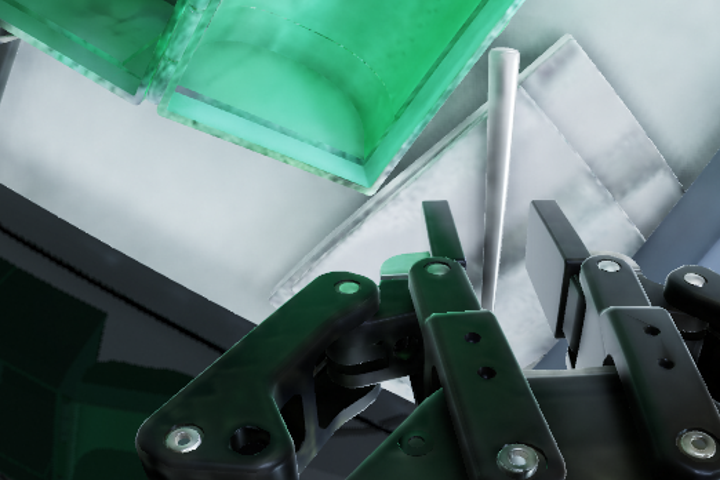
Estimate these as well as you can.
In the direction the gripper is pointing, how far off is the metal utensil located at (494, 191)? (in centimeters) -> 4.5 cm.
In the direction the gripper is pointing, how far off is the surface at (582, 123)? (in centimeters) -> 5.0 cm.
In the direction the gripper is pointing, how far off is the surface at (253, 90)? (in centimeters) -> 3.6 cm.
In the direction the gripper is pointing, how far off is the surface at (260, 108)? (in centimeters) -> 3.2 cm.
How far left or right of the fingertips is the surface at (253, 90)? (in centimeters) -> Left by 7.1 cm.
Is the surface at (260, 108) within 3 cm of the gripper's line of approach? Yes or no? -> No.
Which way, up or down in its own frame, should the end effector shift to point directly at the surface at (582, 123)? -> Up.
